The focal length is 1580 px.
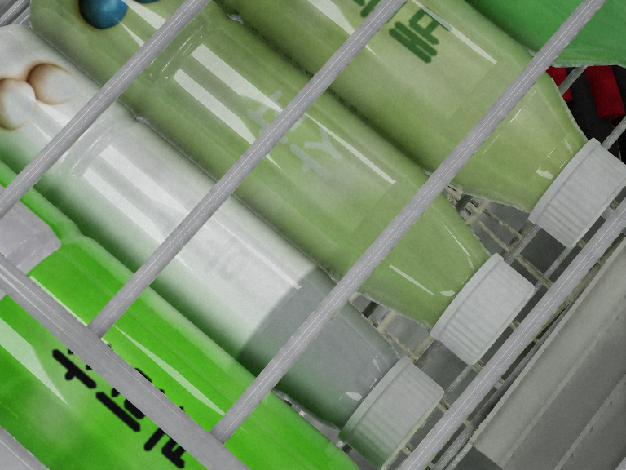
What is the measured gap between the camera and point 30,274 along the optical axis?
44.0 cm

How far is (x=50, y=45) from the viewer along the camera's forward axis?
1.628 feet

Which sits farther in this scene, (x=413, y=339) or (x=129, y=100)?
(x=413, y=339)

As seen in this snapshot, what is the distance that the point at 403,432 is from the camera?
456mm

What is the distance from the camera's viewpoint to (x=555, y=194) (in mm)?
475

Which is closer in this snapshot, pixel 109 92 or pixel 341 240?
pixel 109 92

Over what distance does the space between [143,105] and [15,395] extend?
0.104 meters

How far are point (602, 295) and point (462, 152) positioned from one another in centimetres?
27.1

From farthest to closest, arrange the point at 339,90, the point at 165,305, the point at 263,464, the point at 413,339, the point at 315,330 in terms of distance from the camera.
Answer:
the point at 413,339 > the point at 339,90 > the point at 165,305 > the point at 263,464 > the point at 315,330

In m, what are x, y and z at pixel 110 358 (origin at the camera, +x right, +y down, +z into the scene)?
(-0.029, 0.018, 0.226)

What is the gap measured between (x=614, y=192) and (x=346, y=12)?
97 millimetres

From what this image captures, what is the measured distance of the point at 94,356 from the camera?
227 millimetres

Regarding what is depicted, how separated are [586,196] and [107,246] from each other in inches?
5.70

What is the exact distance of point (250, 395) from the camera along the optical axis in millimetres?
227

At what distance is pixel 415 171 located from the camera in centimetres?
47.7

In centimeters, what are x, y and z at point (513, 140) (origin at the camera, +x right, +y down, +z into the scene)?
(6.0, -2.8, 47.2)

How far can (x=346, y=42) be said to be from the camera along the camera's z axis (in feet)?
0.797

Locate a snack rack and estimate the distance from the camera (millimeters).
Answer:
(200, 441), 223 millimeters
